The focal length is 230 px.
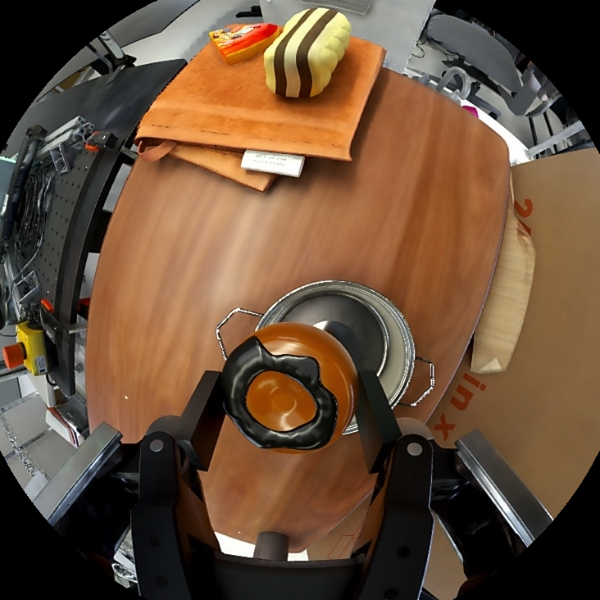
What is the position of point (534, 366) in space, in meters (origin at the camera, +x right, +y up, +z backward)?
(0.170, -0.048, -0.099)

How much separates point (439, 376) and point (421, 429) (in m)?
0.124

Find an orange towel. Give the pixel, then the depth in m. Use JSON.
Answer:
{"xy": [237, 129], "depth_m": 0.126}

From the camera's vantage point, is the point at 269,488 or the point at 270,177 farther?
the point at 269,488

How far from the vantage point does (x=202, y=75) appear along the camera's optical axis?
115 millimetres

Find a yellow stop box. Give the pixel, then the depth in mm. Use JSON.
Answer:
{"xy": [46, 364], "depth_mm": 201}

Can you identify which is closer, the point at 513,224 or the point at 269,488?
the point at 513,224

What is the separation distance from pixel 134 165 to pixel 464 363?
361 mm

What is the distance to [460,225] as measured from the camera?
0.146 meters

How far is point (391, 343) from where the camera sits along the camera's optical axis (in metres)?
0.150

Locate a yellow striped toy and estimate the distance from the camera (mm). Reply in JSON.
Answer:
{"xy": [298, 75], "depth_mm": 89}

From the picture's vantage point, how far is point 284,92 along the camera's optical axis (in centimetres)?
10.8

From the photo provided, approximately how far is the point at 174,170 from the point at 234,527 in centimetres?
40.5

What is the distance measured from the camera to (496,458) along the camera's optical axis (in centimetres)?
3.5

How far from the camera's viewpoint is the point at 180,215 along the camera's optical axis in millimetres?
155

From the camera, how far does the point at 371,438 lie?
0.065 meters

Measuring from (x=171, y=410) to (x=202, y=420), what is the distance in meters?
0.145

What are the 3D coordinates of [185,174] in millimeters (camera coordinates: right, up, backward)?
(-93, 102, -152)

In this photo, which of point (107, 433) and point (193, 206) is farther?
point (193, 206)

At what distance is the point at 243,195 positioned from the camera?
0.152 meters
